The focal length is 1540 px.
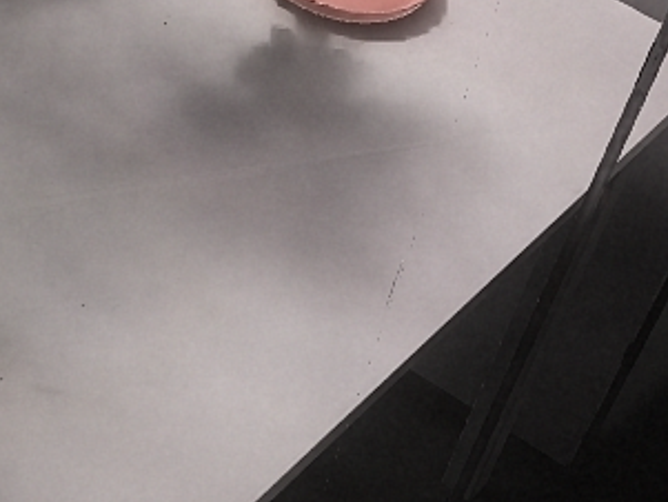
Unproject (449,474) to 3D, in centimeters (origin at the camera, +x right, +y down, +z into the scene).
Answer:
(16.2, 31.5, 218.1)

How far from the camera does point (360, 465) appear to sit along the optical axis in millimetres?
2193

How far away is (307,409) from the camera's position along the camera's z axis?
1.234m

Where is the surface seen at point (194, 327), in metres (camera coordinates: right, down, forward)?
(-0.116, 0.063, 1.274)

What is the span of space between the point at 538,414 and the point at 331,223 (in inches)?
36.84

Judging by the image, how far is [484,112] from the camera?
157.9 cm

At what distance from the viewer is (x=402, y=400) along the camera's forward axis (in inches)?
90.65

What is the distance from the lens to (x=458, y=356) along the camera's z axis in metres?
2.284

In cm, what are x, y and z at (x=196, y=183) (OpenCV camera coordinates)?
(-12.6, -6.2, 140.7)

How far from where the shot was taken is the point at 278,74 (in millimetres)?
1553

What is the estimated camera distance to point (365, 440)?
222.9 cm

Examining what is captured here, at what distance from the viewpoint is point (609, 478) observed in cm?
227.8

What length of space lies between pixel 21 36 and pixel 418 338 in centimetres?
51.2

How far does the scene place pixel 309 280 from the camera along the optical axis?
1344 mm
